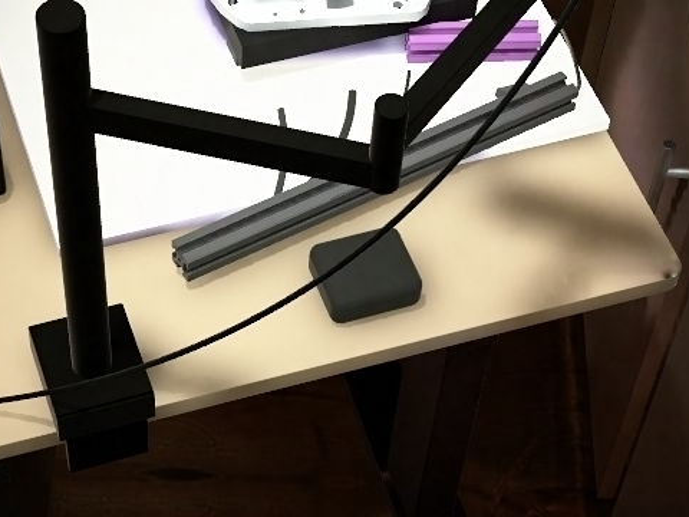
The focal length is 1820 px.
Range to the point at (623, 95)?
(A) 0.90 meters
(B) 1.95 meters
Answer: B
The point at (678, 111) is how far from the point at (244, 16)?
(A) 0.45 meters
(B) 0.24 meters
Answer: A
what's the real distance the point at (607, 65) to the point at (620, 309)
(A) 0.22 meters
(B) 0.16 meters
(C) 0.31 meters
(D) 0.44 meters
Answer: C
Let me know whether the point at (244, 16) is farther from the camera than 2 meters.
(A) Yes
(B) No
Answer: B
Compute the depth of the point at (671, 230) in camera coordinates.
(A) 2.62 meters
(B) 4.09 meters
(C) 6.38 meters
(D) 1.68 meters
Answer: D
